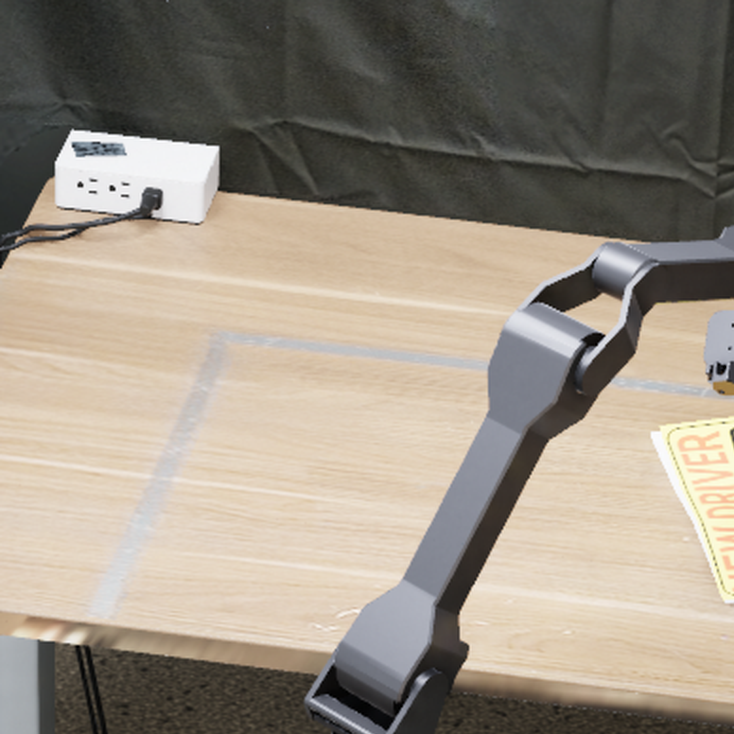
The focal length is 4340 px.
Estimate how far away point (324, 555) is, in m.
3.54
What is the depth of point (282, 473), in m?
3.65
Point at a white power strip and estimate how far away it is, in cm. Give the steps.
Pixel: (110, 190)
Edges: (55, 168), (217, 187)
Size in pixels = sqrt((217 - 55)**2 + (187 - 168)**2) = 163 px
Real size ~ 15.2 cm
Depth = focal length * real size / size in pixels = 4340 * 15.2 / 163 = 404.7 cm
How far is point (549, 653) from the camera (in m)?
3.44
